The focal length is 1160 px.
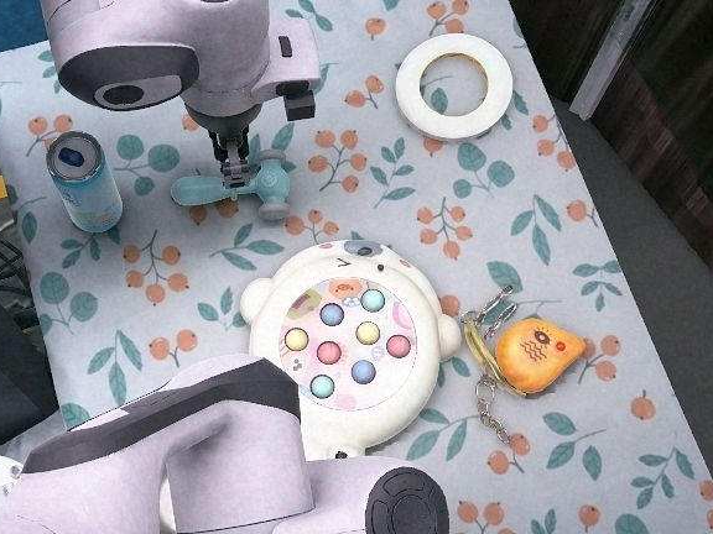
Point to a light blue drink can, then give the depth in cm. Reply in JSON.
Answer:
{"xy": [81, 195], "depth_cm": 113.6}

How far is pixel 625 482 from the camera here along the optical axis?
1189 mm

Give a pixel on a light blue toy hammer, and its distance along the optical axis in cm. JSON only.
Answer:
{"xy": [275, 189], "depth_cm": 123.4}

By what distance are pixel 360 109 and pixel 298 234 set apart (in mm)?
166

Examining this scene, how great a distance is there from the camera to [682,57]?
69.40 inches

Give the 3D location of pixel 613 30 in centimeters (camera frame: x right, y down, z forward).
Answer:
(40.7, -37.6, 185.5)

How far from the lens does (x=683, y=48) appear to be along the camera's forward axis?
1.75 metres

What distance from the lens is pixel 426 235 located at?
49.80 inches

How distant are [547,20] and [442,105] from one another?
27.13 inches

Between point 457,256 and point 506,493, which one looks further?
point 457,256

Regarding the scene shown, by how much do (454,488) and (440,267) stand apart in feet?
0.78

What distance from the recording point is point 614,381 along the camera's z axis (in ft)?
4.01

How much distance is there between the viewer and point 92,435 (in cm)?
62.2

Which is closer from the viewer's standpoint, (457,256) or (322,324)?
(322,324)

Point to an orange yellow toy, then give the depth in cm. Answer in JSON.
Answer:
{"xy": [531, 340], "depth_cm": 119.7}

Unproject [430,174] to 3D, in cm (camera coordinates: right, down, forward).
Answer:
(8.2, -10.2, 128.9)

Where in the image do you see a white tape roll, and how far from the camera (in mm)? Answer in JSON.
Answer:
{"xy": [409, 111], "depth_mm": 1298}

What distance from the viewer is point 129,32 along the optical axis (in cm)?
88.2

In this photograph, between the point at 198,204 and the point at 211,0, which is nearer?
the point at 211,0

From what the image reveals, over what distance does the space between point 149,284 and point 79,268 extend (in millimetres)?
76

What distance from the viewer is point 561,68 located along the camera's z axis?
2037mm
